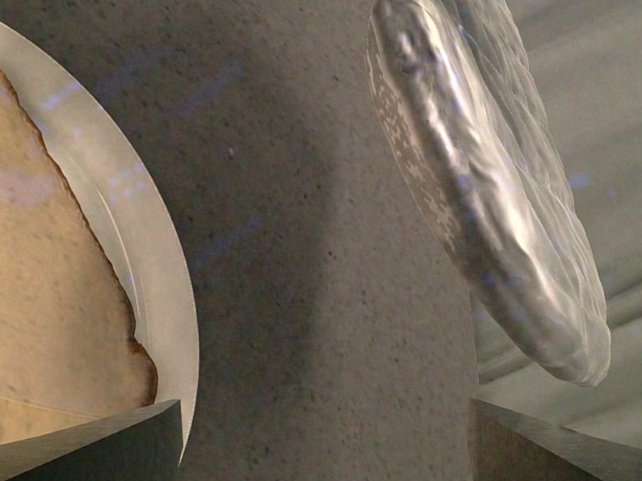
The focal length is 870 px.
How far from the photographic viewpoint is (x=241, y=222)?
0.410 metres

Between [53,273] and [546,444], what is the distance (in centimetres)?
19.9

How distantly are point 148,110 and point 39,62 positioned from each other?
76 millimetres

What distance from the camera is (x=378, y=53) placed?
0.181 metres

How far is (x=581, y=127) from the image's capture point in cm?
63.3

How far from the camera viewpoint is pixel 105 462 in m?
0.128

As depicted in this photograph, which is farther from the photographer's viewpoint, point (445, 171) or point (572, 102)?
point (572, 102)

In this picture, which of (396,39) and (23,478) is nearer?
(23,478)

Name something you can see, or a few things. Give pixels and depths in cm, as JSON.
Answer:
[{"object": "silver oven mitt", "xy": [466, 104], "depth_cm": 18.0}]

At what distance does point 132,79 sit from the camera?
14.89 inches

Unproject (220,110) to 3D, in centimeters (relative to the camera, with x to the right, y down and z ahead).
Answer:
(-4.9, -6.3, 42.7)

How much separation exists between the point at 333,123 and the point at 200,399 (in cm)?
22.9

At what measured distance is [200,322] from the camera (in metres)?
0.362

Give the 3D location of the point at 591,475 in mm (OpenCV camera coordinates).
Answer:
(32, 28, 102)

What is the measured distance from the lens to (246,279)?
0.399m

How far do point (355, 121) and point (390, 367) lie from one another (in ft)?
0.532

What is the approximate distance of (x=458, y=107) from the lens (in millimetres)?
175

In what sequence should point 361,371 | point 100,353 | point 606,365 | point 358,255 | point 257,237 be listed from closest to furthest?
point 606,365 < point 100,353 < point 257,237 < point 361,371 < point 358,255
